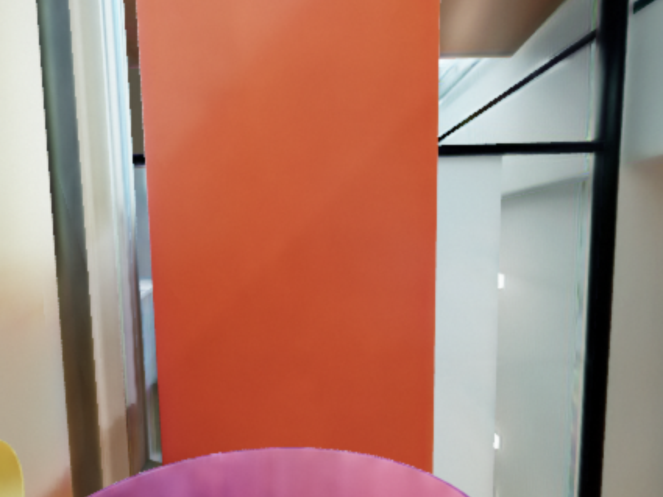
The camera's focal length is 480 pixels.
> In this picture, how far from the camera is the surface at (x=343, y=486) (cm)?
11 cm
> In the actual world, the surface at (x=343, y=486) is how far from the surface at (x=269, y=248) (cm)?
40 cm
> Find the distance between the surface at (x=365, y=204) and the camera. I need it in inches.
20 in
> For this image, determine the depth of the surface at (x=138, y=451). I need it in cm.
51 cm
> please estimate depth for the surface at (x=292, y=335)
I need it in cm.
51 cm
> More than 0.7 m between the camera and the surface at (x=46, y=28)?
no
